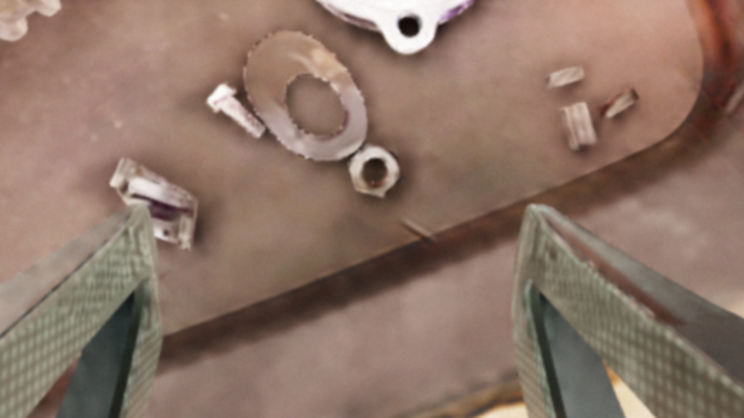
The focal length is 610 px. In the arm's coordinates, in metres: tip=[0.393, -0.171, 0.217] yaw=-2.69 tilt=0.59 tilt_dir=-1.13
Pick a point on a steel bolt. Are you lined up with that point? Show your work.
Steel bolt: at (247, 120)
Going straight down, the gripper lands at: (324, 190)
Gap right in the picture ≈ -0.027 m
Gap up in the picture ≈ 0.024 m
Picture right, in the arm's axes = (cos(yaw), sin(yaw)) = (cos(-2.69), sin(-2.69)) = (-0.900, -0.436)
Picture up, in the arm's axes = (-sin(yaw), cos(yaw)) = (0.436, -0.900)
Move = gap right × picture right + gap up × picture up = -0.027 × (-0.900, -0.436) + 0.024 × (0.436, -0.900) = (0.035, -0.010) m
Target = tip + move = (0.393, -0.171) + (0.035, -0.010) = (0.428, -0.181) m
Length of the move = √(0.035² + (-0.010)²) = 0.036 m
Lined up (within 0.02 m)? 0.036 ≥ 0.02, so no
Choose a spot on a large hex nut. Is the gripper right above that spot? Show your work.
Large hex nut: at (392, 157)
Going straight down, the gripper lands at: (324, 190)
Gap right in the picture ≈ 0.024 m
Gap up in the picture ≈ 0.012 m
Picture right, in the arm's axes = (cos(yaw), sin(yaw)) = (cos(-2.69), sin(-2.69)) = (-0.900, -0.436)
Picture up, in the arm's axes = (-sin(yaw), cos(yaw)) = (0.436, -0.900)
Move = gap right × picture right + gap up × picture up = 0.024 × (-0.900, -0.436) + 0.012 × (0.436, -0.900) = (-0.016, -0.021) m
Target = tip + move = (0.393, -0.171) + (-0.016, -0.021) = (0.377, -0.192) m
Length of the move = √((-0.016)² + (-0.021)²) = 0.026 m
Lined up (within 0.02 m)? 0.026 ≥ 0.02, so no
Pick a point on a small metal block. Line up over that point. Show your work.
Small metal block: at (167, 197)
Going straight down, the gripper lands at: (324, 190)
Gap right in the picture ≈ -0.053 m
Gap up in the picture ≈ -0.002 m
Picture right, in the arm's axes = (cos(yaw), sin(yaw)) = (cos(-2.69), sin(-2.69)) = (-0.900, -0.436)
Picture up, in the arm's axes = (-sin(yaw), cos(yaw)) = (0.436, -0.900)
Move = gap right × picture right + gap up × picture up = -0.053 × (-0.900, -0.436) + (-0.002) × (0.436, -0.900) = (0.047, 0.025) m
Target = tip + move = (0.393, -0.171) + (0.047, 0.025) = (0.440, -0.146) m
Length of the move = √(0.047² + 0.025²) = 0.053 m
Lined up already (within 0.02 m)? 0.053 ≥ 0.02, so no
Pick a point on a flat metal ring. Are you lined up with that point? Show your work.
Flat metal ring: at (291, 54)
Going straight down, the gripper lands at: (324, 190)
Gap right in the picture ≈ -0.012 m
Gap up in the picture ≈ 0.048 m
Picture right, in the arm's axes = (cos(yaw), sin(yaw)) = (cos(-2.69), sin(-2.69)) = (-0.900, -0.436)
Picture up, in the arm's axes = (-sin(yaw), cos(yaw)) = (0.436, -0.900)
Move = gap right × picture right + gap up × picture up = -0.012 × (-0.900, -0.436) + 0.048 × (0.436, -0.900) = (0.032, -0.038) m
Target = tip + move = (0.393, -0.171) + (0.032, -0.038) = (0.425, -0.209) m
Length of the move = √(0.032² + (-0.038)²) = 0.050 m
Lined up (within 0.02 m)? 0.050 ≥ 0.02, so no
